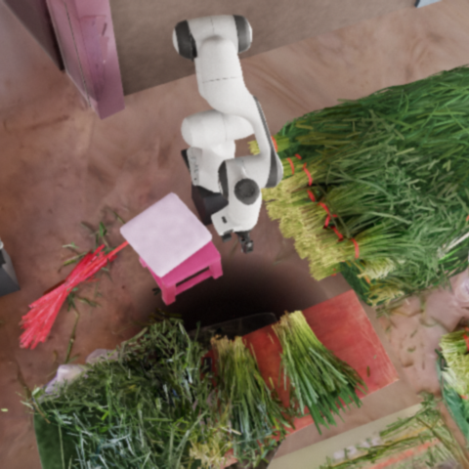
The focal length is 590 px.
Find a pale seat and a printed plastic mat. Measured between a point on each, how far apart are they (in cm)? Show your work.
Pale seat: at (157, 235), depth ≈ 211.6 cm
Printed plastic mat: at (372, 432), depth ≈ 218.7 cm
Difference across the image ≈ 106.1 cm
Depth difference = 218.7 - 211.6 = 7.1 cm
Straight-line distance = √(difference across the image² + depth difference²) = √(106.1² + 7.1²) = 106.3 cm
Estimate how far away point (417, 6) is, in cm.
310.3
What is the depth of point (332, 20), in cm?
287.4
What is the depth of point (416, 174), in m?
2.142
